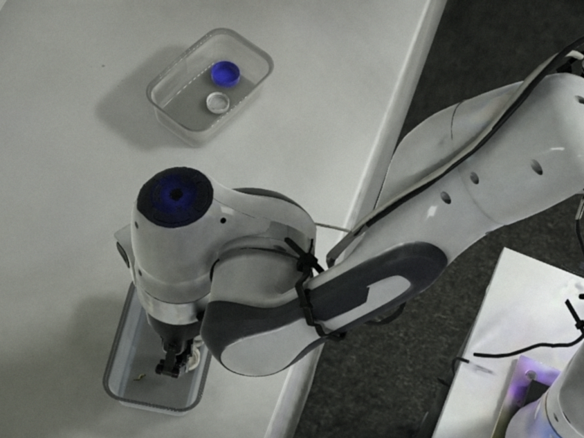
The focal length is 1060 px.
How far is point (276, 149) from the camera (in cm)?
147.0
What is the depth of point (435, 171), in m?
0.846
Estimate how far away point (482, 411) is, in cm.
149.8
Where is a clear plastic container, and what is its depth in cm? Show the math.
Position in the image: (181, 82)
Edges: (164, 126), (253, 43)
Size in the image = sqrt((253 - 164)**2 + (126 - 43)**2) = 122 px
True size ~ 17.5 cm
Depth = focal length * true size / size in the image = 1060 * 17.5 / 122 = 152.0 cm
